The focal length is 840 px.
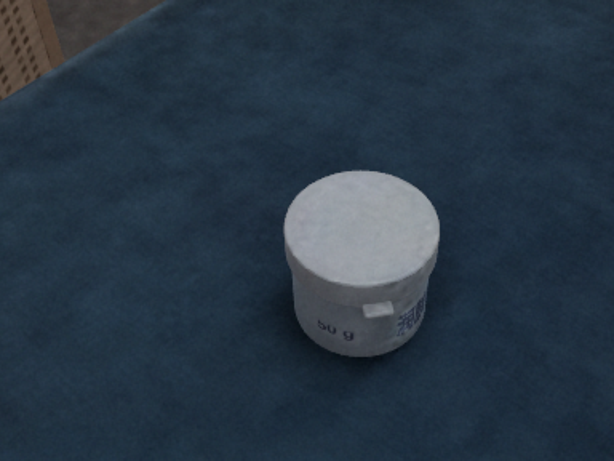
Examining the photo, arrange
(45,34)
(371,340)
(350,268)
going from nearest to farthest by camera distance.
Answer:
(350,268)
(371,340)
(45,34)

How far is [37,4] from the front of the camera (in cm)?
104.9

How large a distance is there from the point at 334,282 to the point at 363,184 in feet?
0.147

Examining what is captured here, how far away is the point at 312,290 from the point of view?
28.3cm

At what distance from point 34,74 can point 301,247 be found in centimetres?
89.1

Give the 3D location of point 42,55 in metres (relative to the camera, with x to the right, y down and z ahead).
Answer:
(-0.344, -0.228, 1.085)

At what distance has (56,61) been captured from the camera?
3.670ft

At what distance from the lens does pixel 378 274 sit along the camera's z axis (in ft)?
0.898

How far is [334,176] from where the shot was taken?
0.997 feet

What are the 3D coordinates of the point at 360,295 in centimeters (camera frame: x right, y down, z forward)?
(1.8, 2.1, 27.5)

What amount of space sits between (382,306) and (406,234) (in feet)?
0.086

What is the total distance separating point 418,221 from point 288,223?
0.044 metres

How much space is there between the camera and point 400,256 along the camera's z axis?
0.278 metres

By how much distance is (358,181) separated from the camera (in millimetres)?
302

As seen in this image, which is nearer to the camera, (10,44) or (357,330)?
(357,330)

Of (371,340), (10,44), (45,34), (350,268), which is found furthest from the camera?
(45,34)

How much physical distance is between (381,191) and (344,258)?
0.110ft

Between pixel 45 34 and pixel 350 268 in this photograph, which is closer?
pixel 350 268

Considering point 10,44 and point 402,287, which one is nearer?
point 402,287

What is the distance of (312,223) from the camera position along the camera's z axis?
0.289 m

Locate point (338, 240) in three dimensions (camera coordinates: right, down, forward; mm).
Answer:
(11, 4, 284)

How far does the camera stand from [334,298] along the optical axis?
27.9 cm

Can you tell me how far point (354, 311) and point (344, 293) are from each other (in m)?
0.012
